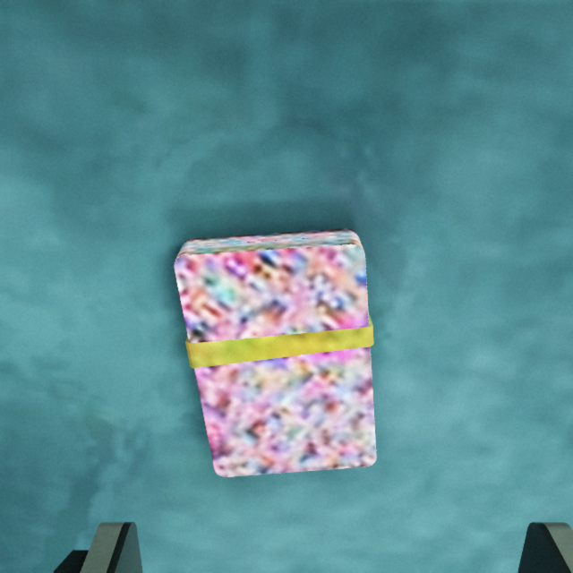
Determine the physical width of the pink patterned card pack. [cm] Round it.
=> 6 centimetres
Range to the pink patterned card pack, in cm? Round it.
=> 17 centimetres
